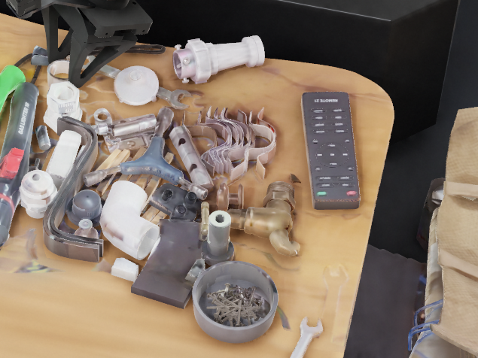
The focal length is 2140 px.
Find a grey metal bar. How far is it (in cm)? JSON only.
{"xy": [200, 175], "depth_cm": 199.9}
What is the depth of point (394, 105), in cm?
227.4
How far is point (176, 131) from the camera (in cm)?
203.5
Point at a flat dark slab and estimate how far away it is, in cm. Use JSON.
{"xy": [185, 237], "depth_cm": 195.8}
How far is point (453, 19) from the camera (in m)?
2.224
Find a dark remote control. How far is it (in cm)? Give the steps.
Position in the image: (337, 185)
Edges: (306, 153), (354, 147)
Size in pixels = √((354 - 306)² + (153 - 147)²) = 48 px
Actual size ≈ 4.6 cm
Distance = focal length × actual size / size in pixels = 2140 × 4.6 / 48 = 205.1 cm
